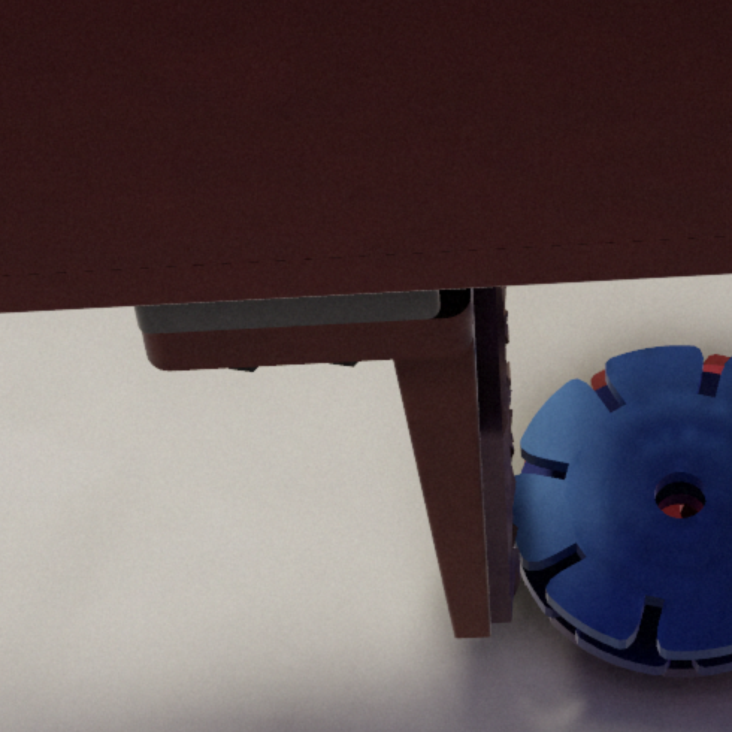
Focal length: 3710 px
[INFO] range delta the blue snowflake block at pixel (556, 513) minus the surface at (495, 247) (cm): 8.2
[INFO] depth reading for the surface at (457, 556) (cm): 33.8
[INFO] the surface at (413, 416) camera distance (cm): 31.5
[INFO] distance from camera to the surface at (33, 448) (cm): 38.4
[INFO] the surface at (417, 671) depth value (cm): 36.9
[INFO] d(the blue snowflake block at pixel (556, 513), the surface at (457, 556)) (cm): 2.0
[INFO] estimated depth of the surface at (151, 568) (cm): 37.6
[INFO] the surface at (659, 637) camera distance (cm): 34.9
